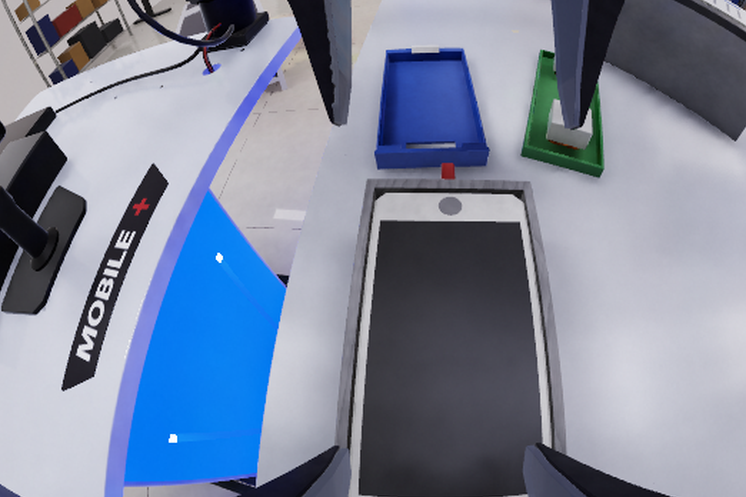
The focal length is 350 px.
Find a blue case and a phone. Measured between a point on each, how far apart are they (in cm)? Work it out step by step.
Blue case: at (429, 112), depth ≈ 22.7 cm
Phone: at (449, 256), depth ≈ 12.0 cm
Difference across the image ≈ 8.6 cm
Depth difference = 22.7 - 12.0 = 10.7 cm
Straight-line distance = sqrt(difference across the image^2 + depth difference^2) = sqrt(8.6^2 + 10.7^2) = 13.7 cm
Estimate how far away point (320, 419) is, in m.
0.126
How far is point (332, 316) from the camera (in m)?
0.152
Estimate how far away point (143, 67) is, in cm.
32.6
